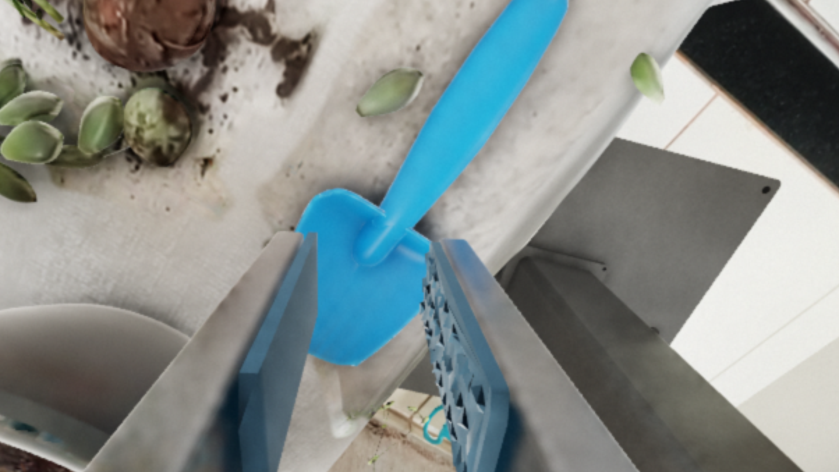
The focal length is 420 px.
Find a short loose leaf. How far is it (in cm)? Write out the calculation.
Pixel: (645, 64)
Edges: (632, 61), (663, 91)
Size in pixels = sqrt((663 - 632)^2 + (91 - 61)^2) = 43 px
Actual size ≈ 1.8 cm
Distance from the camera = focal length * actual size / size in pixels = 420 * 1.8 / 43 = 17.6 cm
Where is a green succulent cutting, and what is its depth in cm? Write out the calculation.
Pixel: (154, 110)
Edges: (17, 201), (19, 64)
Size in pixels = sqrt((19 - 17)^2 + (201 - 64)^2) = 137 px
Actual size ≈ 5.8 cm
Distance from the camera = focal length * actual size / size in pixels = 420 * 5.8 / 137 = 17.8 cm
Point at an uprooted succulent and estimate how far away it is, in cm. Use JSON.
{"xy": [177, 2], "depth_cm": 14.6}
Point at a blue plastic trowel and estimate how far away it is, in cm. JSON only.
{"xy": [376, 272], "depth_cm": 21.4}
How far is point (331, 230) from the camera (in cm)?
20.2
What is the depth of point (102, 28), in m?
0.150
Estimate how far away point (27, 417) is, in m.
0.121
